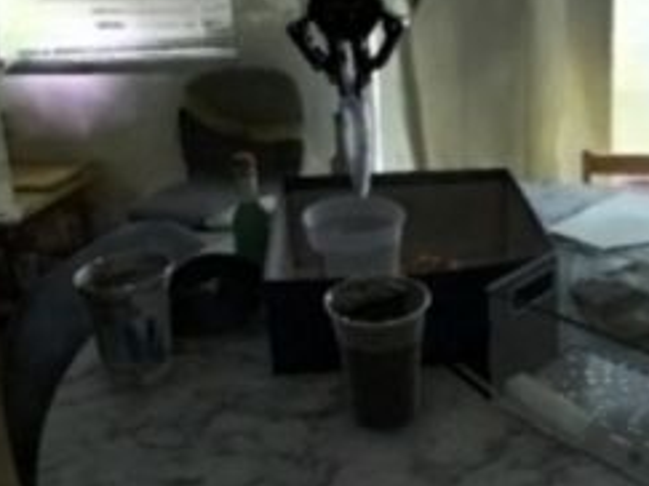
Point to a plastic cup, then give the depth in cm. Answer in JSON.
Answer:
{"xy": [375, 303], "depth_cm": 72.4}

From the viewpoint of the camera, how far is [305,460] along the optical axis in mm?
715

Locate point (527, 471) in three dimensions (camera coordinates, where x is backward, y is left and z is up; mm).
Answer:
(-675, -175, -188)

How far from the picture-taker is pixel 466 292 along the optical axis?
0.784 metres

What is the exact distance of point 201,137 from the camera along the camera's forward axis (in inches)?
95.53

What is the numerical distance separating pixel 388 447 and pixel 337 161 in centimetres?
55.8

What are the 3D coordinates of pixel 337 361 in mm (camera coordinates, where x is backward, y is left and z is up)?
(-831, -18, -118)

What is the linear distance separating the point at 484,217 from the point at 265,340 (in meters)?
0.348

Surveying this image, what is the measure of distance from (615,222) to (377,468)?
1.984 feet

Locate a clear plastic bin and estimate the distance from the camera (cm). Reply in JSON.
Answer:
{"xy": [615, 351], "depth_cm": 61.8}

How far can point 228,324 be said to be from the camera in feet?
3.017

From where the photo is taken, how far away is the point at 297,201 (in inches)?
40.85

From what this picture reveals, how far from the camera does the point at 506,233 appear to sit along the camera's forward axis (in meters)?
1.051

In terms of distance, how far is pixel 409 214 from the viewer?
3.428ft

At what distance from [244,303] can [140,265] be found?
0.422ft

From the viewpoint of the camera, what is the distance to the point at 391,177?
1.025 meters
